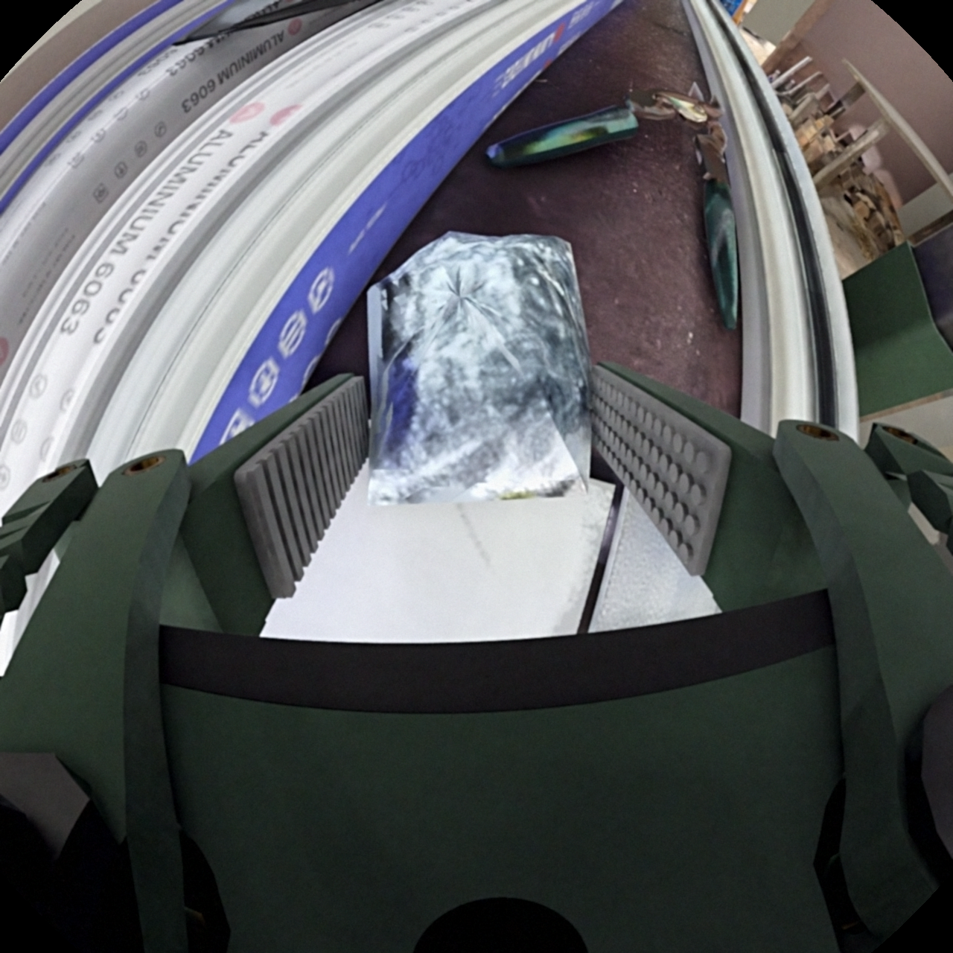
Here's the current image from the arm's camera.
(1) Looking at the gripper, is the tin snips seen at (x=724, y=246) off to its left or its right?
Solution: right
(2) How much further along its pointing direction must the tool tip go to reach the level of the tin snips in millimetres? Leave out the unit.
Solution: 115
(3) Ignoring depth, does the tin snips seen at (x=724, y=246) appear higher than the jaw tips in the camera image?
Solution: yes
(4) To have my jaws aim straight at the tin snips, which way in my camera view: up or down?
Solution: up
